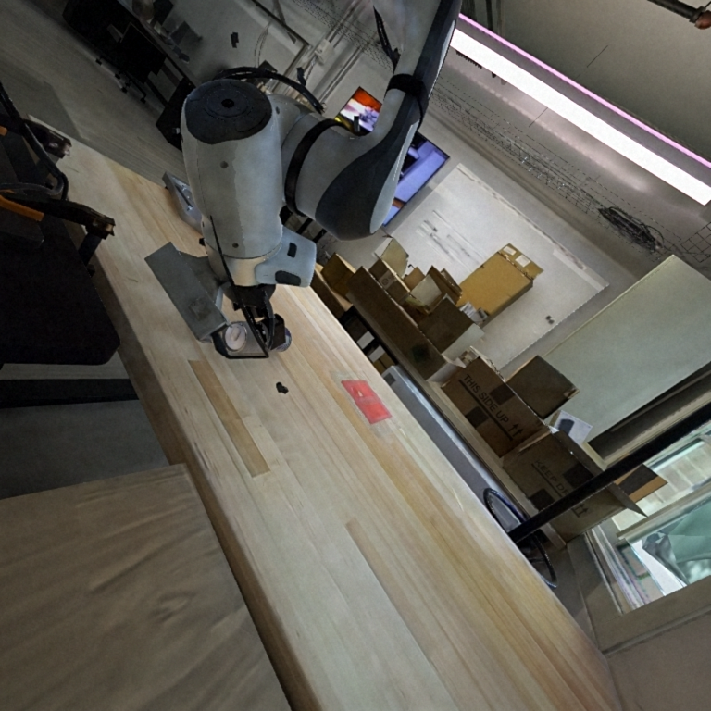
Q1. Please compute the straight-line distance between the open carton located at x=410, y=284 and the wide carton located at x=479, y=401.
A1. 84.5 cm

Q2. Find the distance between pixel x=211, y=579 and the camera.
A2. 29.2 cm

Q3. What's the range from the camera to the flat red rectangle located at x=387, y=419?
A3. 83.3 cm

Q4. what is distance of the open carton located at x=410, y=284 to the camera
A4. 204.2 cm

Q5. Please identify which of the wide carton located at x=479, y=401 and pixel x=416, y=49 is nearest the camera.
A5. pixel x=416, y=49

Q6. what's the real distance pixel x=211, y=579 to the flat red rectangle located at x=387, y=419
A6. 58.2 cm

